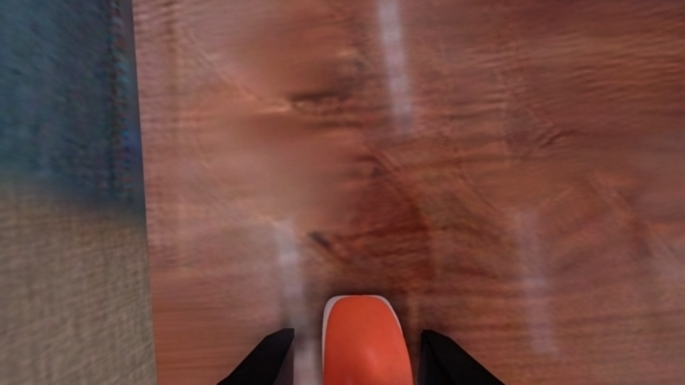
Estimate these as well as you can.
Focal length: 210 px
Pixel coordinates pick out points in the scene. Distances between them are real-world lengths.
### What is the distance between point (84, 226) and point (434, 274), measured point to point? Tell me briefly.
The distance is about 186mm.

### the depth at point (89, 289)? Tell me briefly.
114mm or so.

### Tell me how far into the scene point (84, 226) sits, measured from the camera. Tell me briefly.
The depth is 114mm.

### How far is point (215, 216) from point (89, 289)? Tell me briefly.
About 88mm, straight-line.

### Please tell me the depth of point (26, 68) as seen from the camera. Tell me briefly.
Roughly 99mm.

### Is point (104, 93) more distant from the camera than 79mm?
yes

